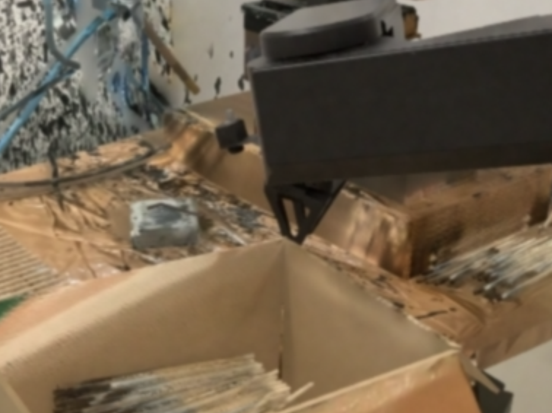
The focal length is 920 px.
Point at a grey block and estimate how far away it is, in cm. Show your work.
Location: (151, 232)
Endpoints: (130, 225), (198, 221)
Apparent size = √((198 − 130)² + (225 − 221)²) = 68 px
Actual size ≈ 8.2 cm
Depth = focal length × actual size ÷ apparent size = 920 × 8.2 ÷ 68 = 110.9 cm
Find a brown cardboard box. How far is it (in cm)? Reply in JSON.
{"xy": [390, 412], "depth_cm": 60.0}
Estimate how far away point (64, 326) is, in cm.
71.2
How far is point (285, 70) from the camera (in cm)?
59.5
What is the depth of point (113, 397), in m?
0.72
